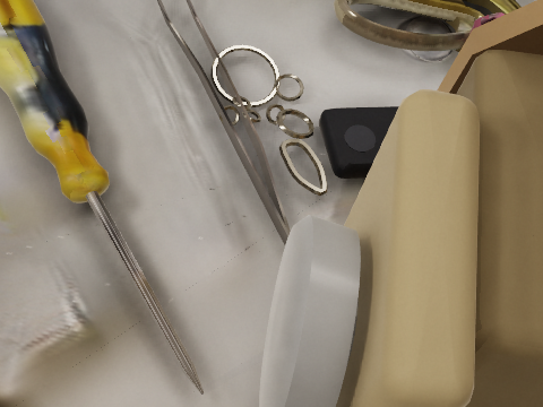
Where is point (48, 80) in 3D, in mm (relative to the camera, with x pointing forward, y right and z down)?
(395, -84, -46)

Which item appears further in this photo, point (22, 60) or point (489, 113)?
point (22, 60)

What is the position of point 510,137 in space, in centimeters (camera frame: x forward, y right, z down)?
(30.3, 6.9, -1.9)

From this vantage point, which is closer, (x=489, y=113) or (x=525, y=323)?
(x=525, y=323)

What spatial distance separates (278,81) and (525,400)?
188mm

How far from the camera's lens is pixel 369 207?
1.022ft

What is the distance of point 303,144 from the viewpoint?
42.1cm

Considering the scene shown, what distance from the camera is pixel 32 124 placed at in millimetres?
391

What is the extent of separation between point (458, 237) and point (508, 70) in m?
0.072

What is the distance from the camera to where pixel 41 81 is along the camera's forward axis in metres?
0.394

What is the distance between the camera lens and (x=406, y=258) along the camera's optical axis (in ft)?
0.869

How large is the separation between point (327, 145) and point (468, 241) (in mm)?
160

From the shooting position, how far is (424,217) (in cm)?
27.0

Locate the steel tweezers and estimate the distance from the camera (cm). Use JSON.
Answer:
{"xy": [276, 208], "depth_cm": 40.8}

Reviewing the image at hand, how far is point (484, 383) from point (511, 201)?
0.169 feet

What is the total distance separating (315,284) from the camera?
0.276m

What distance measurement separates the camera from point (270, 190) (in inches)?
16.23

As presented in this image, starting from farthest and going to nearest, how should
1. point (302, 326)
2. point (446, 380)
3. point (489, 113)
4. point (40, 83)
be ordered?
1. point (40, 83)
2. point (489, 113)
3. point (302, 326)
4. point (446, 380)
